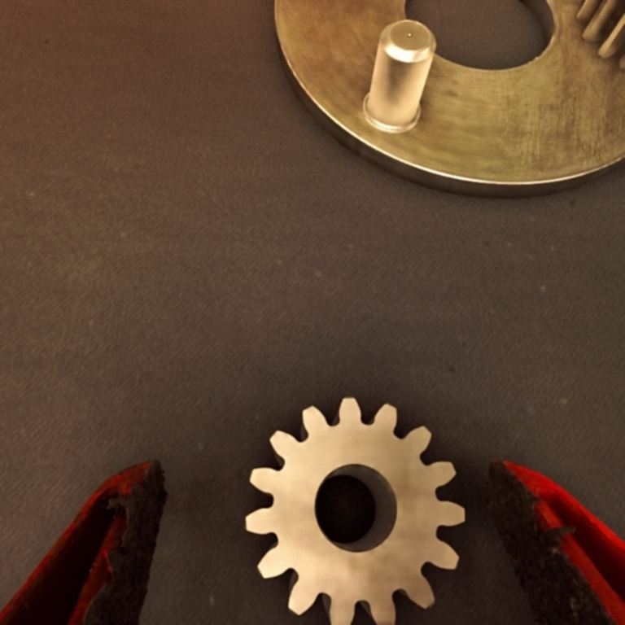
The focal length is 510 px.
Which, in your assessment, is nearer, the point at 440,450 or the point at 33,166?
the point at 440,450

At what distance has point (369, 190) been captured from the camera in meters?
0.154

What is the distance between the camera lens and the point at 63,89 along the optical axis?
0.538 ft

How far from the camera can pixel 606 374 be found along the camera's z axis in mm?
136

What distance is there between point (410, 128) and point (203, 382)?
0.095 meters

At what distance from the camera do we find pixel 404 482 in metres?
0.100

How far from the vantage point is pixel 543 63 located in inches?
6.50

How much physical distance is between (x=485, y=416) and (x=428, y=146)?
3.09 inches

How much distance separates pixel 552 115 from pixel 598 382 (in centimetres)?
8.1

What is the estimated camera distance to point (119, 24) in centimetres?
17.5

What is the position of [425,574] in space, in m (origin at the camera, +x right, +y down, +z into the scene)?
(0.026, 0.060, 0.117)

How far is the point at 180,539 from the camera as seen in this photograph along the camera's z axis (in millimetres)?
117

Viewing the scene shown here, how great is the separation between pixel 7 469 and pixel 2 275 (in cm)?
5.2

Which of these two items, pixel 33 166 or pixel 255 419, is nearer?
pixel 255 419

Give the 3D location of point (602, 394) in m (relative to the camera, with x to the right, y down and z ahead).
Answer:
(0.076, 0.021, 0.134)

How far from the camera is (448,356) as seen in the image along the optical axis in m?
0.136

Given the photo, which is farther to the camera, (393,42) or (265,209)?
(265,209)
